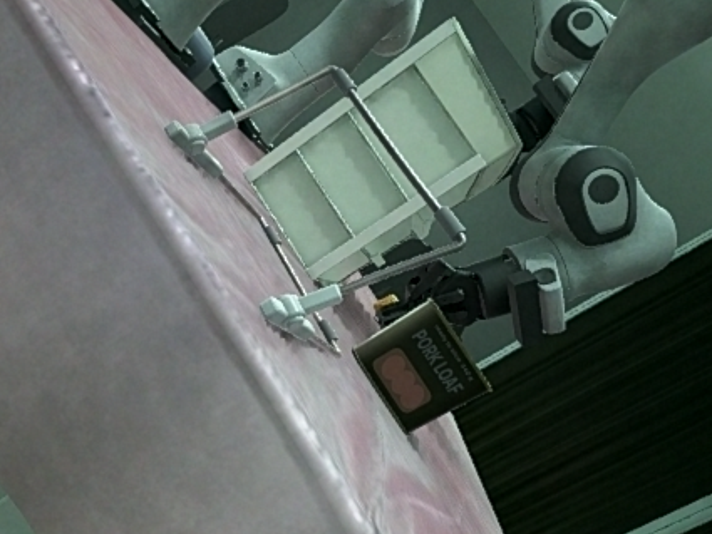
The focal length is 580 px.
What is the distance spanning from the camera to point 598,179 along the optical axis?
718 millimetres

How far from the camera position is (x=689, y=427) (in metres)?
1.689

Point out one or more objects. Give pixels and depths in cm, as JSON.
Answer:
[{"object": "meat can", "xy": [414, 347], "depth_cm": 52.8}, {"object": "grey metal rod stand", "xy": [292, 312], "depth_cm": 32.0}]

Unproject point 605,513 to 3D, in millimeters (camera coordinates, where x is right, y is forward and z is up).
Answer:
(659, 1672, -681)

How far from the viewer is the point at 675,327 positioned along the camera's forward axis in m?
1.748

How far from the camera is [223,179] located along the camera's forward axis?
436 millimetres

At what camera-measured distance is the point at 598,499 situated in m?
1.682

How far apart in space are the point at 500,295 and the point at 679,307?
1.223 m

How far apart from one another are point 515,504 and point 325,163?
144.0 centimetres

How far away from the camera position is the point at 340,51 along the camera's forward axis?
45.50 inches

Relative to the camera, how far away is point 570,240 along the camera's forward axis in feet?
2.454

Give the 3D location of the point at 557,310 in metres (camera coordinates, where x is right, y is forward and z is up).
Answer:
(0.217, 0.705, -0.054)

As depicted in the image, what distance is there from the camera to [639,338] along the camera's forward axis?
175.7cm
